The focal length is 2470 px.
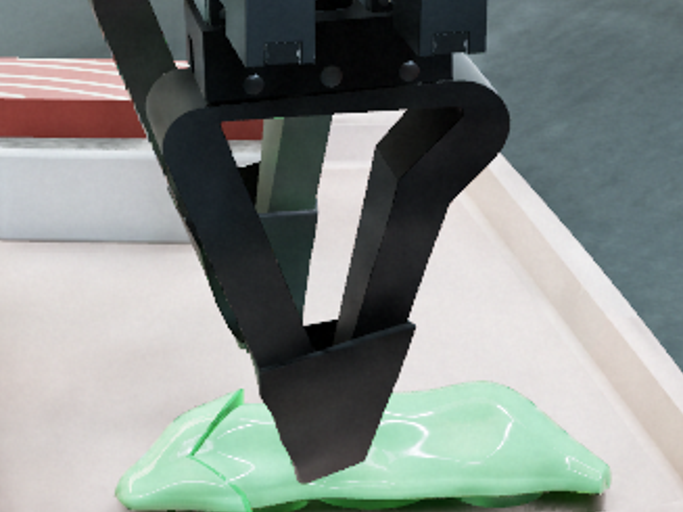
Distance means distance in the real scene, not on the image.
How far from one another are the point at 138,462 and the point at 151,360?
0.203 feet

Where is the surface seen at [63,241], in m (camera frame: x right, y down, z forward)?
(-0.062, -0.003, 0.549)

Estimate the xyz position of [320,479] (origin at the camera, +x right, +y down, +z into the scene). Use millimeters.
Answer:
(-4, 40, 440)

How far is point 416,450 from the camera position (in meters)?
0.444

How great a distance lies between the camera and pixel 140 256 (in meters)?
0.546

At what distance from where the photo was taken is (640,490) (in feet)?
1.498

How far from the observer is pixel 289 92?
1.216ft

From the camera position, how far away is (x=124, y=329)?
511mm

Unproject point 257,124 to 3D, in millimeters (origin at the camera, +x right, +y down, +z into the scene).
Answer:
(-18, -29, 547)

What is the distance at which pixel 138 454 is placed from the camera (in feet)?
1.512

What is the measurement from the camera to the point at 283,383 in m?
0.403

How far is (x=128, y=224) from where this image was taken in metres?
0.549

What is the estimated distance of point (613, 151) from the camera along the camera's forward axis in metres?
0.625
